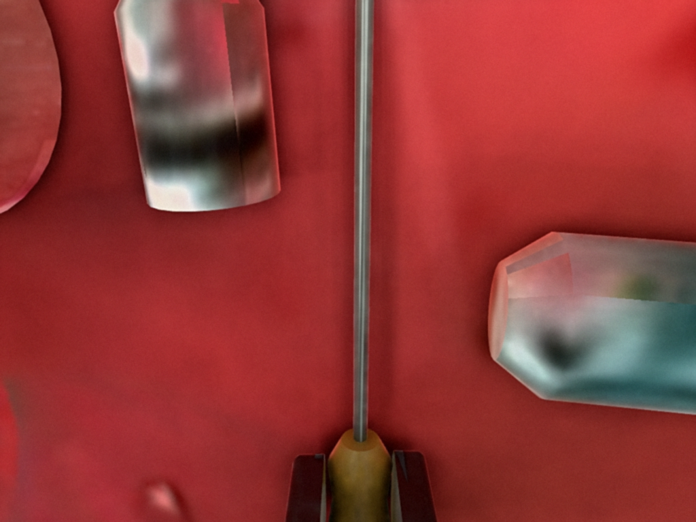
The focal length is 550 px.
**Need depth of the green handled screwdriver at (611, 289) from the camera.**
3.1 in

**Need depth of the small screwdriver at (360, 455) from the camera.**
4.4 in

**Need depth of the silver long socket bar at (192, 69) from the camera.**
3.2 in

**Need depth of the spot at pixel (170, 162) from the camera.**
3.4 in

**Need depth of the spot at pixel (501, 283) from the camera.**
3.6 in

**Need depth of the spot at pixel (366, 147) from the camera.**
3.7 in

